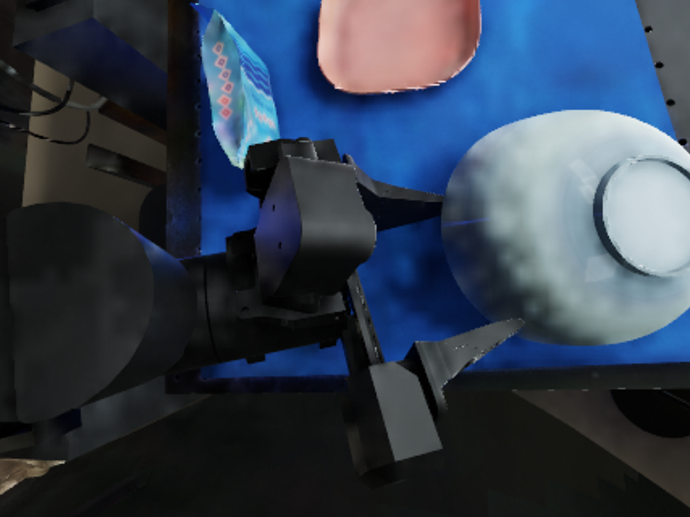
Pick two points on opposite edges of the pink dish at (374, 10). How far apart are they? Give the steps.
Physical size ≈ 13.6 cm
Edge pixels: (320, 22), (481, 15)
Apparent size = sqrt((481 - 320)^2 + (22 - 15)^2) = 161 px
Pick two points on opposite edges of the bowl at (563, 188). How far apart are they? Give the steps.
Physical size ≈ 12.5 cm
Edge pixels: (580, 109), (580, 345)
Apparent size = 345 - 109 = 236 px
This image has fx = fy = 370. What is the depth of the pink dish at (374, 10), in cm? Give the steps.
Distance = focal length * physical size / apparent size = 370 * 13.6 / 161 = 31.3 cm
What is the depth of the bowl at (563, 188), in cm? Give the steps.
Distance = focal length * physical size / apparent size = 370 * 12.5 / 236 = 19.6 cm
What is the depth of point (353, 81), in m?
0.334
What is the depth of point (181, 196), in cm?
37.5
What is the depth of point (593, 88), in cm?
27.9
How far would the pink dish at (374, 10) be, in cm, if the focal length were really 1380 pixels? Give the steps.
Distance = focal length * physical size / apparent size = 1380 * 13.6 / 161 = 116.6 cm
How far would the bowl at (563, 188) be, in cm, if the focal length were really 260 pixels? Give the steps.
Distance = focal length * physical size / apparent size = 260 * 12.5 / 236 = 13.8 cm
